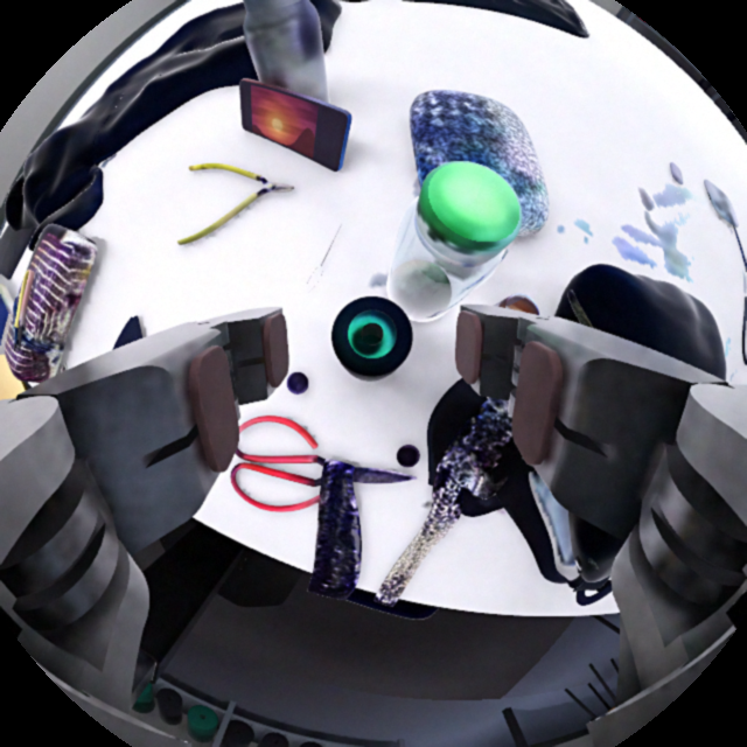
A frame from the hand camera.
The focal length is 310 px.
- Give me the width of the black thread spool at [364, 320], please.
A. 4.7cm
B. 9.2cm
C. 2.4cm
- A.
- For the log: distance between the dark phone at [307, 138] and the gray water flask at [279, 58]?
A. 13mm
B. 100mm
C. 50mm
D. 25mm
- B.
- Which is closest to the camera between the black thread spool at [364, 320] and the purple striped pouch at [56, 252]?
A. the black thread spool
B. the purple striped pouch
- A.
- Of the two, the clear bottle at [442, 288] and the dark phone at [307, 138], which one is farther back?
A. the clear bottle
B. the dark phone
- B.
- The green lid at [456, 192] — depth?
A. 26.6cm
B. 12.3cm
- B.
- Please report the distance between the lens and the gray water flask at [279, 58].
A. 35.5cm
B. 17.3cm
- B.
